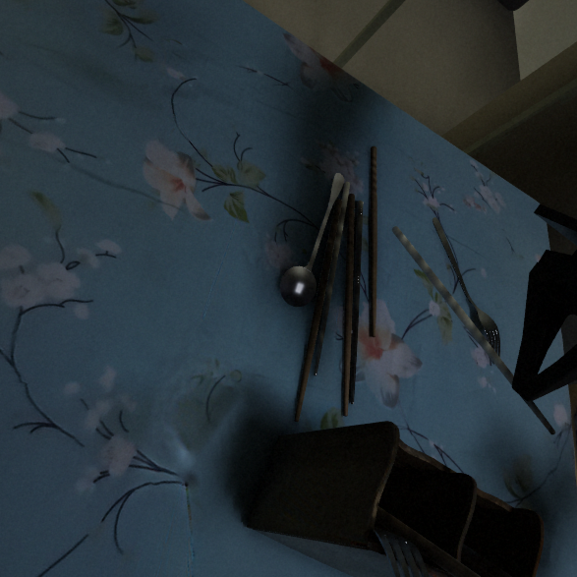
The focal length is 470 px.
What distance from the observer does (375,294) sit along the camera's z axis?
495 mm

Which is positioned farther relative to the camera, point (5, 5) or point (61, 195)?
point (5, 5)

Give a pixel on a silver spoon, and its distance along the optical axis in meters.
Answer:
(300,295), 0.437 meters

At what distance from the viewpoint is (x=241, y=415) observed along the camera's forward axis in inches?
15.09

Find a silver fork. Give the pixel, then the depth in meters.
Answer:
(385, 536), 0.254 meters

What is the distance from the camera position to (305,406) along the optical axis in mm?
416

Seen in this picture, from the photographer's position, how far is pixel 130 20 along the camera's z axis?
1.437 feet

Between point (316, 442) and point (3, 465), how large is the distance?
0.651ft

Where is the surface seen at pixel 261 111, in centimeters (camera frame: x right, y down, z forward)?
(-2.8, -18.5, 49.4)

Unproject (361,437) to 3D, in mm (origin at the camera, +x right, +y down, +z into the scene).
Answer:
(47, 96, 304)

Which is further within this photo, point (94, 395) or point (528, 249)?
point (528, 249)

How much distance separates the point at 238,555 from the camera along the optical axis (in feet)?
1.144

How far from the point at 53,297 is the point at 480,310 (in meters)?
0.470

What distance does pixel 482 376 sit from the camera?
21.91 inches

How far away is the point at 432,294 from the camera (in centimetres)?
55.4

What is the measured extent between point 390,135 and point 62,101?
387 millimetres

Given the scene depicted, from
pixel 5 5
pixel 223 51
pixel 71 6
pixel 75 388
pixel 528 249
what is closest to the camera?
pixel 75 388

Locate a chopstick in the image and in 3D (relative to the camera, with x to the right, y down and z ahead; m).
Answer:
[468, 325], at (0.130, 0.027, 0.341)

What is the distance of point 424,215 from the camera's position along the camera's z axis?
59.1 centimetres

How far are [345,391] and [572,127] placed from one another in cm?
162.5
